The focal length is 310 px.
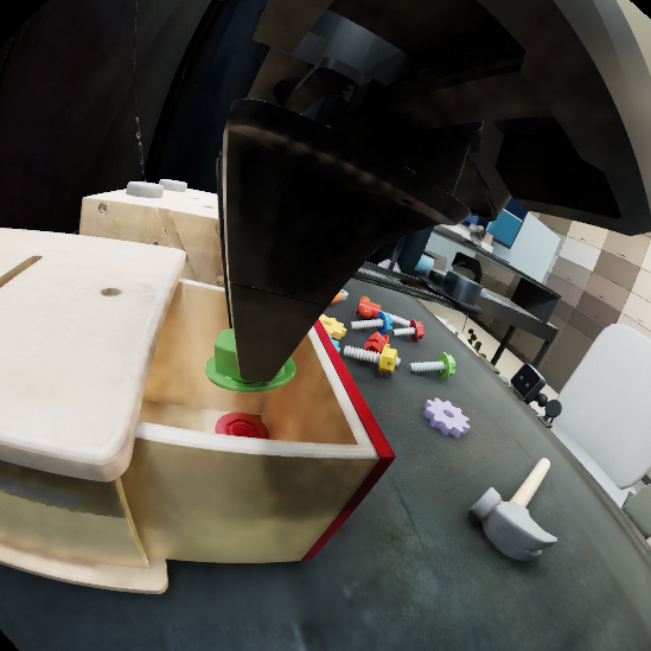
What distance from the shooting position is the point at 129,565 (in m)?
0.09

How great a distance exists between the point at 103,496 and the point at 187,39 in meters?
0.94

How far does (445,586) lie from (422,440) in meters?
0.14

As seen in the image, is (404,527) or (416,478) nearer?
(404,527)

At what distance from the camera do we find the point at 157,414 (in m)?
0.17

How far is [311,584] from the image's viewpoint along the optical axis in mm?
116

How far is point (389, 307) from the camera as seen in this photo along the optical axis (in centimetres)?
60.5

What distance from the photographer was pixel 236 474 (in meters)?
0.08

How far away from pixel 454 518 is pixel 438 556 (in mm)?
40

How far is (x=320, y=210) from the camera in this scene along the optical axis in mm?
75

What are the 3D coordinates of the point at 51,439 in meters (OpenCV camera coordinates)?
(-0.053, 0.021, 0.040)

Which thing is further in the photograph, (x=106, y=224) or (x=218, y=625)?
(x=106, y=224)

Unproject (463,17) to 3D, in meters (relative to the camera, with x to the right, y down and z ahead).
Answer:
(0.019, -0.045, 0.025)

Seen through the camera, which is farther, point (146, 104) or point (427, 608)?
point (146, 104)

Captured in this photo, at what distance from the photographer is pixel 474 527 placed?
172 millimetres

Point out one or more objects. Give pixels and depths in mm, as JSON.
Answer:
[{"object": "yellow headed bolt", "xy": [385, 355], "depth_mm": 326}, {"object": "purple gear", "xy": [450, 422], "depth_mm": 275}, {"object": "green headed bolt", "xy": [442, 365], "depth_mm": 370}, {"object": "hammer", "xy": [516, 528], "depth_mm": 145}]

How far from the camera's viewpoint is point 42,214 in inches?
11.35

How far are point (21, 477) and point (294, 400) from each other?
12.7 centimetres
